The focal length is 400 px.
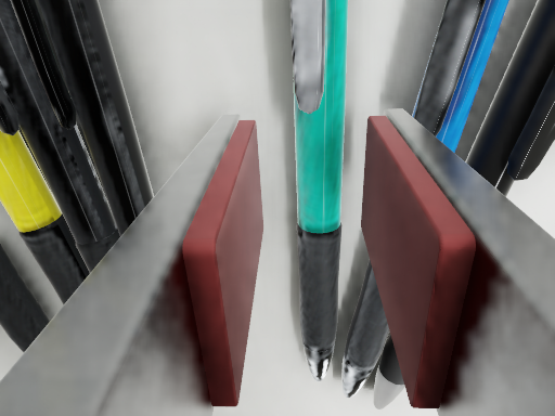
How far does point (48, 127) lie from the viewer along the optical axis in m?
0.08

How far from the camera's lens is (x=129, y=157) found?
0.09 m

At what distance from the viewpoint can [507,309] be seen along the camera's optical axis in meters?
0.03

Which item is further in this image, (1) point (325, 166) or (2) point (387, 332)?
(2) point (387, 332)

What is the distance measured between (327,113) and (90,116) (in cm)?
4.8

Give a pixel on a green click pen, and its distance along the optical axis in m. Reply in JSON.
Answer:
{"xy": [326, 124], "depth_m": 0.078}

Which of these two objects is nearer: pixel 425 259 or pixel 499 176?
pixel 425 259

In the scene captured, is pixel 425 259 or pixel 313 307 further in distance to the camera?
pixel 313 307

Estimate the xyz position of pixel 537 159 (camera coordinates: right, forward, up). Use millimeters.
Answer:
(50, 76, 9)

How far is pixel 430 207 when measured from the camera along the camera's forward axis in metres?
0.04

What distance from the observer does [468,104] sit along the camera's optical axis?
76mm

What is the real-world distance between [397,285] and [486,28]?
5.0cm

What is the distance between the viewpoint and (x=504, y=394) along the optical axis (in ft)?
0.10

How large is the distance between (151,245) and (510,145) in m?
0.07

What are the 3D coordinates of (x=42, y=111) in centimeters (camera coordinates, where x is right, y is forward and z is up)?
(-4.8, 8.0, 2.0)

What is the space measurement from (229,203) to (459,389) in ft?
0.10

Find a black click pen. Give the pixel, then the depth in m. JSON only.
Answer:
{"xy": [87, 26], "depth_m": 0.074}

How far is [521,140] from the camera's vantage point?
0.247 feet

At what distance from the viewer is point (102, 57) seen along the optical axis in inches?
3.02
